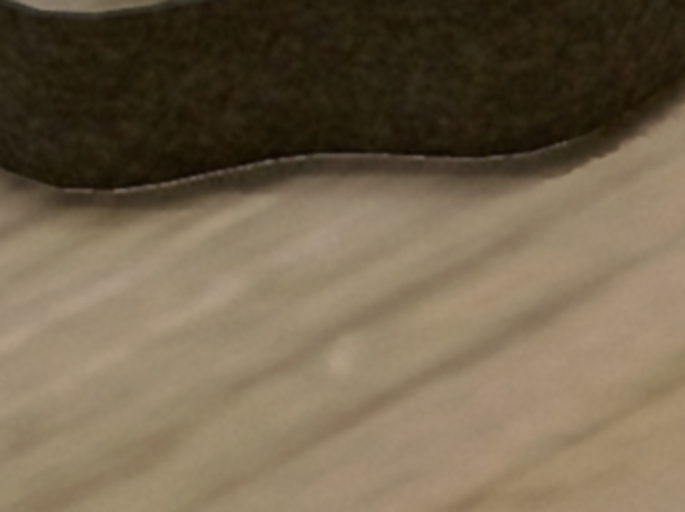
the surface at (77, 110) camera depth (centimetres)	52.6
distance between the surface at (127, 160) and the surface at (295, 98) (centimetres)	1.7
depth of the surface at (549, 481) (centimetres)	49.4
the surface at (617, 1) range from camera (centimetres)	52.9
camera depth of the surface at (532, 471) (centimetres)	49.6
